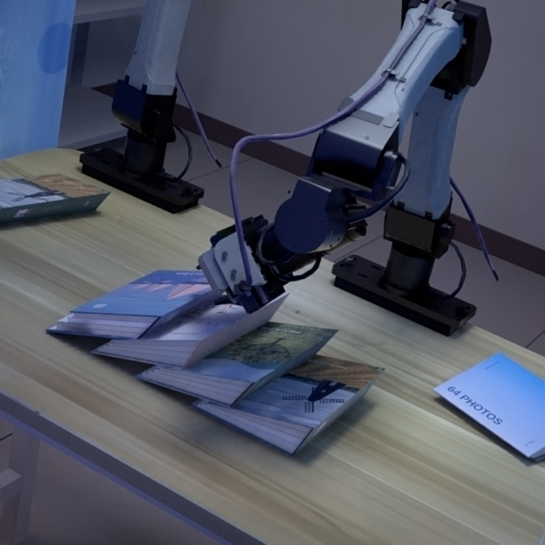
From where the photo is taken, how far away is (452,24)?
1.318 m

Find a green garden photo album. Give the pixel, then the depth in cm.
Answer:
(220, 378), 128.6 cm

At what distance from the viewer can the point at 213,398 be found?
130.1cm

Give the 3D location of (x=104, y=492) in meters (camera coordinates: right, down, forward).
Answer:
(-0.331, 0.434, 2.374)

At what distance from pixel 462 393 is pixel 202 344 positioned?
1.111ft

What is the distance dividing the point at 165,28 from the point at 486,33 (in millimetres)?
525

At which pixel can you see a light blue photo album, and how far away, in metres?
(521, 416), 1.401 metres

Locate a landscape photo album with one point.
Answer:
(26, 207)

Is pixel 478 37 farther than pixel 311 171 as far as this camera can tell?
Yes

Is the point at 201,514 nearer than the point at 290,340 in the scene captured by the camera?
Yes

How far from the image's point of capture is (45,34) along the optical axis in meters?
1.869

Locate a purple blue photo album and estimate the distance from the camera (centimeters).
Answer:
[122,317], 134.2 centimeters

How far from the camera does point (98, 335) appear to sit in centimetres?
136.4

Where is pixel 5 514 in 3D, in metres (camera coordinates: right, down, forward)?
(-0.482, 0.436, 2.167)

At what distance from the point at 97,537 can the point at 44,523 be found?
0.338ft

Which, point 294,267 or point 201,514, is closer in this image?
point 201,514

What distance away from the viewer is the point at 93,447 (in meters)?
1.220

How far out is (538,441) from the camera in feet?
4.479

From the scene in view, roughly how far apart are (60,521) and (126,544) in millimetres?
135

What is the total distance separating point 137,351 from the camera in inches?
52.97

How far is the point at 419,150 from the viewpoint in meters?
1.490
